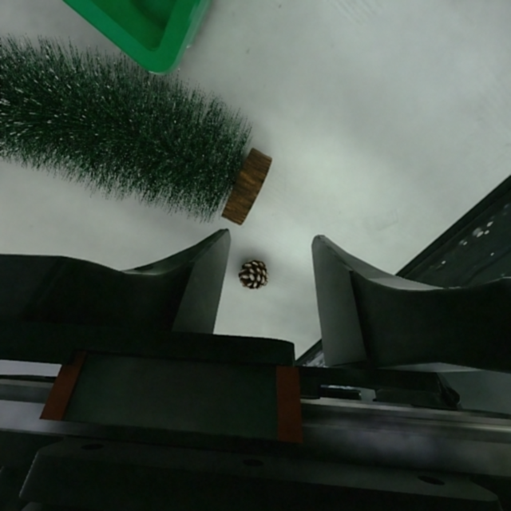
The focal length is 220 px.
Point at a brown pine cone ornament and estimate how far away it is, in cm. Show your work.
Pixel: (254, 270)
Endpoints: (248, 260), (258, 289)
Apparent size = sqrt((258 - 248)^2 + (289 - 260)^2) = 31 px
Actual size ≈ 4.1 cm
Depth = focal length * actual size / apparent size = 220 * 4.1 / 31 = 29.1 cm
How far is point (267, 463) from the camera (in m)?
0.026
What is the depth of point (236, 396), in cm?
2.6
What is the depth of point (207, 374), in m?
0.027
